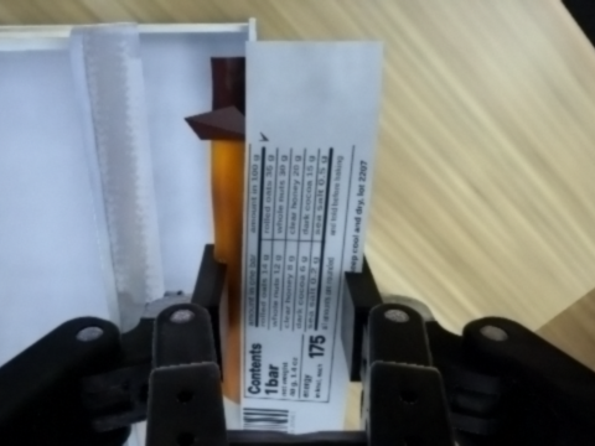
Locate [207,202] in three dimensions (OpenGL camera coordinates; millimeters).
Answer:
(-49, 11, -275)

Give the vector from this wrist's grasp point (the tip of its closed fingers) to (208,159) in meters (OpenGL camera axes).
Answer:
(-0.042, 0.049, -0.110)

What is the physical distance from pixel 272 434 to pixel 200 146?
20.0 centimetres

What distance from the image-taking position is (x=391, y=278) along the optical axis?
0.310 metres

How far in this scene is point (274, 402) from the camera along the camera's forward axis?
0.153 metres

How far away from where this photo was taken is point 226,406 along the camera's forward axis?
6.16 inches

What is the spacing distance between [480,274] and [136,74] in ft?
0.797

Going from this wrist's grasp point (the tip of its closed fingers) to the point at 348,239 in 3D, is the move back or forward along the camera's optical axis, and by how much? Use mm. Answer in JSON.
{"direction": "back", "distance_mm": 25}

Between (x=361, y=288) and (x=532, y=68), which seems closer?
(x=361, y=288)

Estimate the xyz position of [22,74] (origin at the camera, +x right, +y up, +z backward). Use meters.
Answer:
(-0.080, 0.043, -0.143)

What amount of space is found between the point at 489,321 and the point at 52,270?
136 millimetres

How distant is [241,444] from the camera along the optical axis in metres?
0.079

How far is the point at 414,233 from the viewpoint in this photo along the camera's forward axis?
300 millimetres

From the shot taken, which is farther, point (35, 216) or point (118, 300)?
point (35, 216)

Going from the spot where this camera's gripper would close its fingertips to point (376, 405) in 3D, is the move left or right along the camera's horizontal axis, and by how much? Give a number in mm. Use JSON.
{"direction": "right", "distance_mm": 17}

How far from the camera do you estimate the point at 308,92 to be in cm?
11.7

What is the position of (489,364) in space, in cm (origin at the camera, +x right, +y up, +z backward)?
(3.7, -2.8, -10.2)

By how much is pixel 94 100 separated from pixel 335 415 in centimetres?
11.2

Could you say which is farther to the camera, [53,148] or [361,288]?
[53,148]

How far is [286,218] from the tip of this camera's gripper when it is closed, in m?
0.031

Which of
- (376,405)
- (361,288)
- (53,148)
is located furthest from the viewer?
(53,148)

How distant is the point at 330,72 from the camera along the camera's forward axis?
4.52 inches

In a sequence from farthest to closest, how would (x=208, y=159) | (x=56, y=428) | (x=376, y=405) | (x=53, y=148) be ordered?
(x=208, y=159), (x=53, y=148), (x=56, y=428), (x=376, y=405)

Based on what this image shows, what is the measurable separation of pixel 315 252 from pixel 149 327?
1.79 inches

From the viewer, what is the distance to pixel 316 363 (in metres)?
0.146

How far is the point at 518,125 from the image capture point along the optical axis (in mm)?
280
